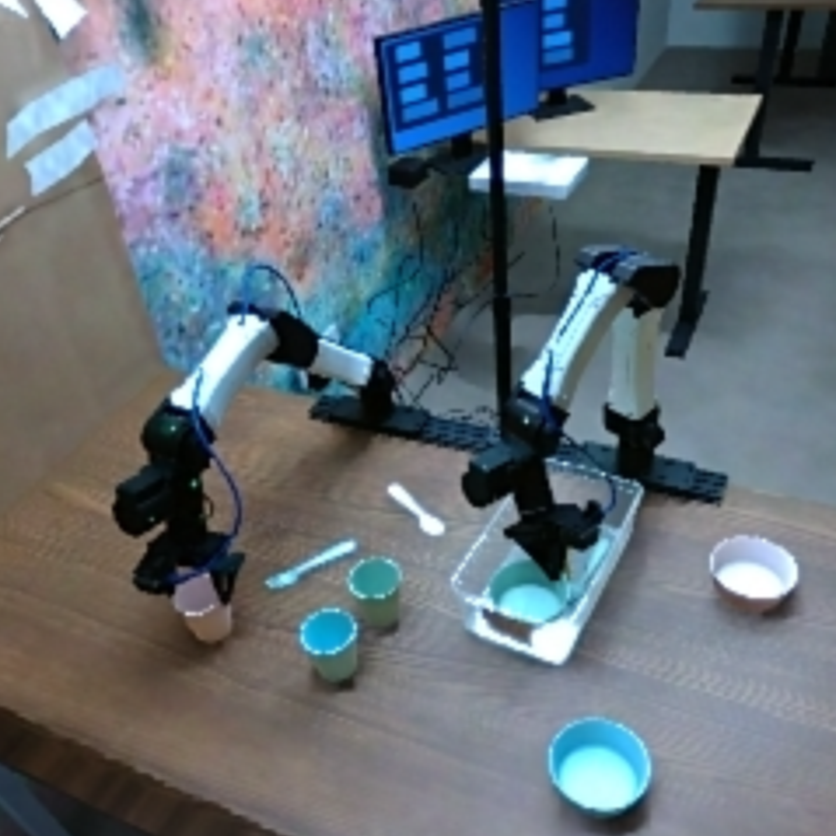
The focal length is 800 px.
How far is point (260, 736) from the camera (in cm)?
108.9
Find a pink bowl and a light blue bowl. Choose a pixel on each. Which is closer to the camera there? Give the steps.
Pink bowl: at (760, 561), depth: about 120.8 cm
Light blue bowl: at (610, 750), depth: about 101.7 cm
Depths: 101.7 < 120.8
Closer: light blue bowl
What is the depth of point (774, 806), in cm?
95.1
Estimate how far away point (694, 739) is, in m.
1.023
